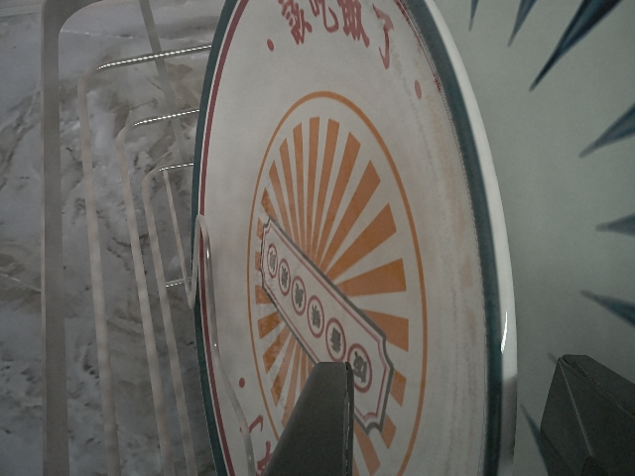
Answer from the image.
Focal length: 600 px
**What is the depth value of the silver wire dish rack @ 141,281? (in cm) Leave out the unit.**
21.0

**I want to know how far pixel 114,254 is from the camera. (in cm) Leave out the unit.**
27.9

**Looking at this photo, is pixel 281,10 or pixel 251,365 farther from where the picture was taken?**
pixel 251,365

